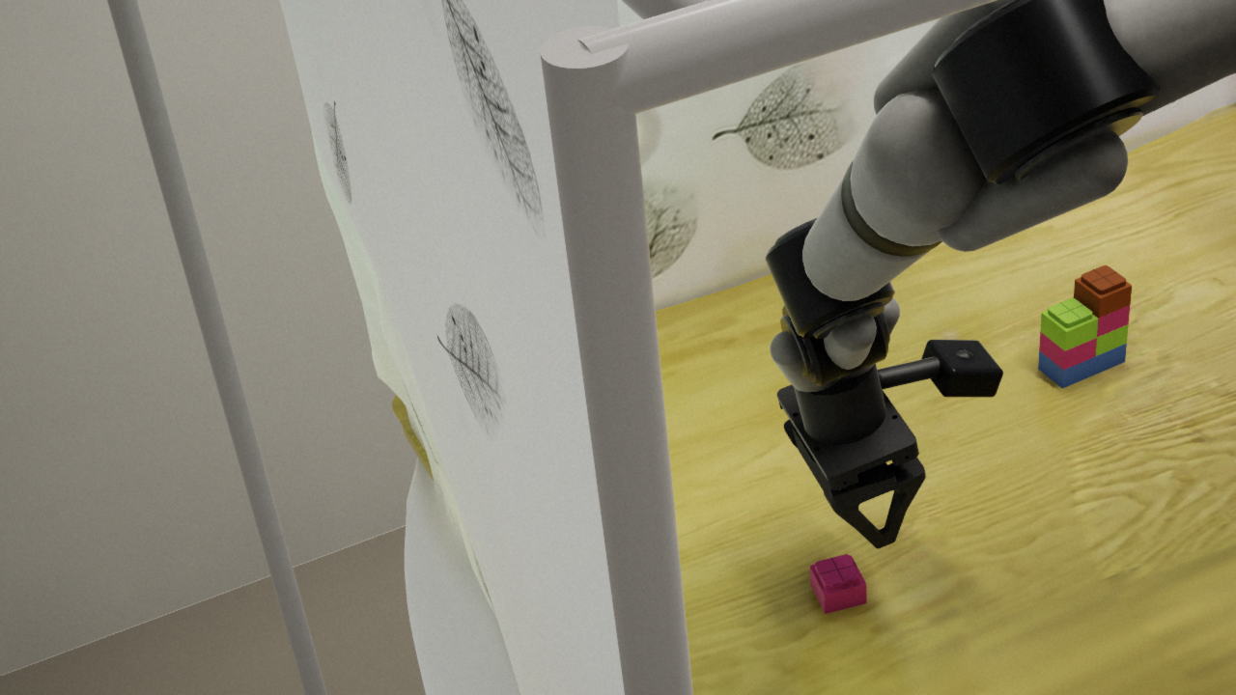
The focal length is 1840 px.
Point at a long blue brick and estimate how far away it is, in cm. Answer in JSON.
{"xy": [1101, 366], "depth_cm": 149.8}
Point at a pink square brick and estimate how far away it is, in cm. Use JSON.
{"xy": [832, 585], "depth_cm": 130.3}
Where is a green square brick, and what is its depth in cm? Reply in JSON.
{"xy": [1062, 319], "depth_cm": 146.1}
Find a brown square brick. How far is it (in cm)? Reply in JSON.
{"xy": [1109, 298], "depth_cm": 145.9}
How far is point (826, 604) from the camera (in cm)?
130.9
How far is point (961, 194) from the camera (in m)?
0.880
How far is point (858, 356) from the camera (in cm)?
112.5
